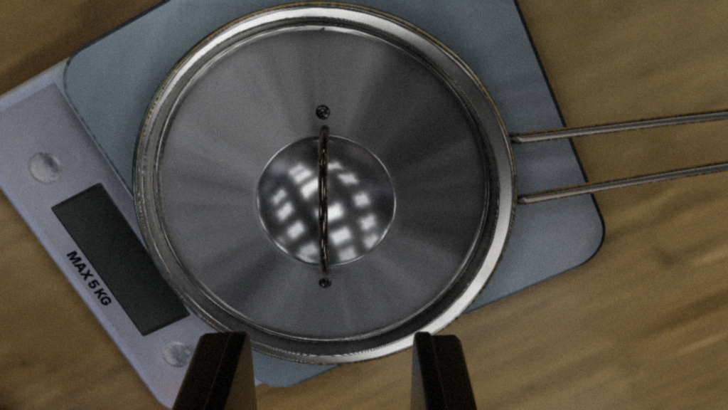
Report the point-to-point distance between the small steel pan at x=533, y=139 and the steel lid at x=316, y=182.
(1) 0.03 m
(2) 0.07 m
(2)
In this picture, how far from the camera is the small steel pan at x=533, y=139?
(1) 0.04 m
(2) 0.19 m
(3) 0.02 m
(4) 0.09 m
(2)
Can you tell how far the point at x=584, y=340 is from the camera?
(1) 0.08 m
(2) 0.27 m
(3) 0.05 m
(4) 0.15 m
(2)
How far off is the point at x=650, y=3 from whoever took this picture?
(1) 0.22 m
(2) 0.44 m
(1)
